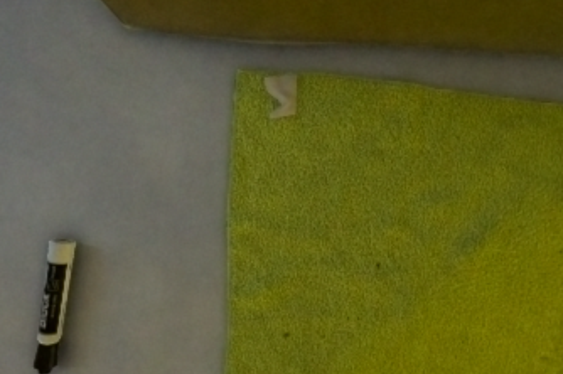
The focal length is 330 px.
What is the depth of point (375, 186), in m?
0.290
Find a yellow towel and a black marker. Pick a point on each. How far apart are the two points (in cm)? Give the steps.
Yellow towel: at (481, 219), depth ~ 29.6 cm
Black marker: at (66, 248), depth ~ 27.5 cm
Offset in the image plane ~ 36.3 cm
Depth offset = 29.6 - 27.5 = 2.1 cm
Total distance = sqrt(offset in the image plane**2 + depth offset**2) = sqrt(36.3**2 + 2.1**2) = 36.4 cm
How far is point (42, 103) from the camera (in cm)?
27.5
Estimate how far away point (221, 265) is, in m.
0.296
